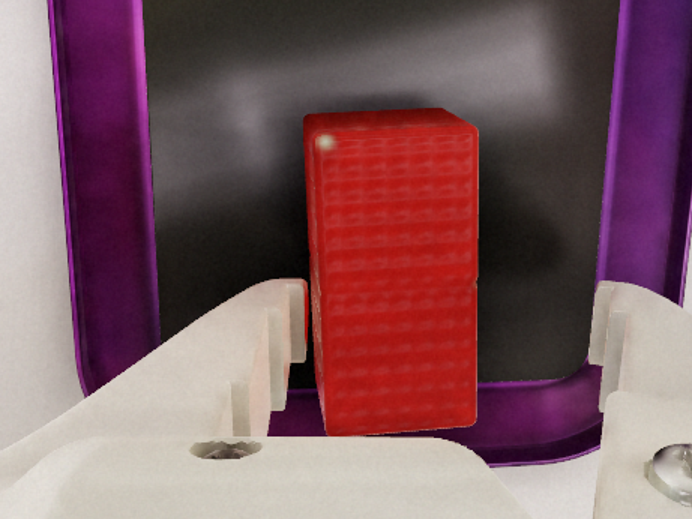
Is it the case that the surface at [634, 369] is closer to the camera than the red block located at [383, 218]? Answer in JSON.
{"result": true}
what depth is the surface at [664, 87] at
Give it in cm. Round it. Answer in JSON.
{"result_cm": 13}
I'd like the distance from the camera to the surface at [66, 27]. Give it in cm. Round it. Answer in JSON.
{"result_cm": 12}
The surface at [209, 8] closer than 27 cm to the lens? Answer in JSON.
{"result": true}
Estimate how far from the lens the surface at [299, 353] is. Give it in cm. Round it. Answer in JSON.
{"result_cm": 12}
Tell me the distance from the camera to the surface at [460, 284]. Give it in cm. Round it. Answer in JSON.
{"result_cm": 11}
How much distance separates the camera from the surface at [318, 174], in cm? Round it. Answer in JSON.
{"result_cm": 11}
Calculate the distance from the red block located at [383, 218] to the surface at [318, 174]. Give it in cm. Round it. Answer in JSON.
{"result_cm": 1}
